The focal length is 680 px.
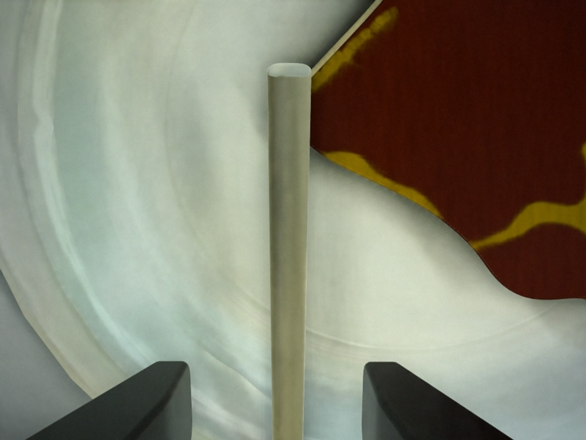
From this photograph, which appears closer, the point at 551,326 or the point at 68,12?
the point at 68,12

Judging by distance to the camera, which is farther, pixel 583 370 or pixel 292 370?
pixel 583 370

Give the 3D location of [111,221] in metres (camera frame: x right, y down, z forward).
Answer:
(-0.033, 0.000, 0.122)

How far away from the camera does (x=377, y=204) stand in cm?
12.8

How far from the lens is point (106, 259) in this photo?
0.12 m

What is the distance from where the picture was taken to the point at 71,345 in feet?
0.40

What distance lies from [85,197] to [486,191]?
0.225 ft

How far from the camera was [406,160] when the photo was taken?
0.367 feet

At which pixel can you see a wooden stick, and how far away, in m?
[286,101], 0.088 m

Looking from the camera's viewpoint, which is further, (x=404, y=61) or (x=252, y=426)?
(x=252, y=426)

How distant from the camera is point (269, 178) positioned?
0.310 ft

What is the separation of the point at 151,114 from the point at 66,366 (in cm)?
4.8

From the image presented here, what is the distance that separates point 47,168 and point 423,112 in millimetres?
62

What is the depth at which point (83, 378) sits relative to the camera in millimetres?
123

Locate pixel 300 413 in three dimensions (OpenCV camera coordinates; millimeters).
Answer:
(1, 33, 116)

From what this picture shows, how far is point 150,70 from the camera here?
0.12m

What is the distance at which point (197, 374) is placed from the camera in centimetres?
13.1

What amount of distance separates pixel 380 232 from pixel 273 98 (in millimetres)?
49
